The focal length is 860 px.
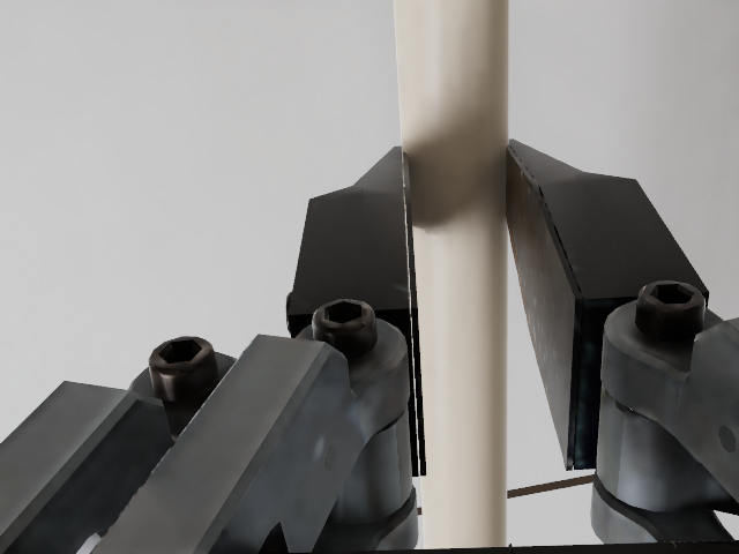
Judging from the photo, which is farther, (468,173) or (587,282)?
(468,173)

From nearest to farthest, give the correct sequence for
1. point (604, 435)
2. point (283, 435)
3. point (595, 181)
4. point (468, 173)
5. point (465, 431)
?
point (283, 435) < point (604, 435) < point (595, 181) < point (468, 173) < point (465, 431)

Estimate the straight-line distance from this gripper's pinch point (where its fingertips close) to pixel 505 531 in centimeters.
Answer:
7.0

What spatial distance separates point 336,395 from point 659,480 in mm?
31

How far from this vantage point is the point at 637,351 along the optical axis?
68 millimetres

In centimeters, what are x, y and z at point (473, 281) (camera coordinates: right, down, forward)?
(1.6, 0.1, 12.9)

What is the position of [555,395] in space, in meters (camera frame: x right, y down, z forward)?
(0.020, 0.013, 0.091)

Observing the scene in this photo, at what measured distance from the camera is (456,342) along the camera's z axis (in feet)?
0.439

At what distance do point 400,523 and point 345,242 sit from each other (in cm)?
3.0

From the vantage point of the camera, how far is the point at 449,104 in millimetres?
116

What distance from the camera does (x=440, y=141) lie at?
119mm

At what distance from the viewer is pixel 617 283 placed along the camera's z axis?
7.9cm

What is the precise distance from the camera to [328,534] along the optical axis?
0.075 m

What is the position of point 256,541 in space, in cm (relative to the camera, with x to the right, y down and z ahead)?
(-0.7, 1.5, 5.0)

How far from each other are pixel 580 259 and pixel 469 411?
2.41 inches

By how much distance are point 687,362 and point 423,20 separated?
6.4 cm

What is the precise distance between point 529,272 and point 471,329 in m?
0.028

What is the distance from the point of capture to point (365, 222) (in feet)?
0.310

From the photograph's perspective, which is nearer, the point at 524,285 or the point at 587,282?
the point at 587,282

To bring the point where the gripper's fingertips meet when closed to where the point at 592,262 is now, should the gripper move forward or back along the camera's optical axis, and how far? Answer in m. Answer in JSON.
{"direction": "back", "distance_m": 0.052}

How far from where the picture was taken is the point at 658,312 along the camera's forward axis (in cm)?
6.7

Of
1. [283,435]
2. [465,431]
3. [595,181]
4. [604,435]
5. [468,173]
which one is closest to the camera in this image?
[283,435]

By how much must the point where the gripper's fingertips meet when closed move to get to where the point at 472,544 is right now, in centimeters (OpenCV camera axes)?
(0.5, 6.6, 1.8)

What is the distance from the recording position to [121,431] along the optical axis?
5.5 cm

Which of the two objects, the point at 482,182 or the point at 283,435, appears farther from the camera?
the point at 482,182
